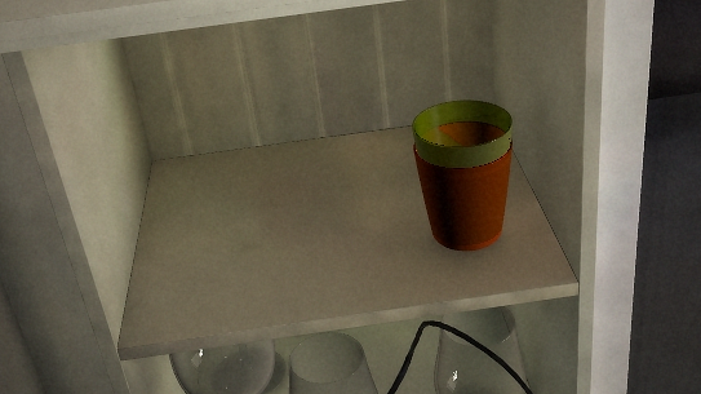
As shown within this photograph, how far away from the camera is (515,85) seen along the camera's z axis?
2.686 feet

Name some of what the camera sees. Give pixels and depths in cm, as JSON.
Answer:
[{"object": "green cup", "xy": [457, 127], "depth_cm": 75.0}, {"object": "orange cup", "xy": [458, 199], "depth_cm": 70.5}]

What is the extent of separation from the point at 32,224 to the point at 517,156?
0.508 m

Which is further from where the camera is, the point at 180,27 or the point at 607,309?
the point at 607,309

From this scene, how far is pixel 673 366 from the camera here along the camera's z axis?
8.148 feet

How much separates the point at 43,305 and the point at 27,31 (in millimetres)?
568

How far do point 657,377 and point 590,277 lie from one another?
1919mm

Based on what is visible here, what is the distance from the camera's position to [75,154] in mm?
650

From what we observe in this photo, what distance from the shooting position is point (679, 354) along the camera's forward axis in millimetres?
2518

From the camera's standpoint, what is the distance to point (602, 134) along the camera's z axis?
3.232 ft

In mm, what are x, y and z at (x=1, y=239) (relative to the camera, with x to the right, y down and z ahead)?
(-368, 45, 988)

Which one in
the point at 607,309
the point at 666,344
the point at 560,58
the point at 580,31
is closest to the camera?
the point at 580,31

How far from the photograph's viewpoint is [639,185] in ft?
3.362

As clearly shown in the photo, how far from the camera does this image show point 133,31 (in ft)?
1.821

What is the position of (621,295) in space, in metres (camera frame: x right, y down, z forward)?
(0.324, 0.117, 1.104)

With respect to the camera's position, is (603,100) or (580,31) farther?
(603,100)

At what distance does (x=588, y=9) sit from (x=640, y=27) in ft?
1.236

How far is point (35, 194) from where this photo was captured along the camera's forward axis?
0.964 meters
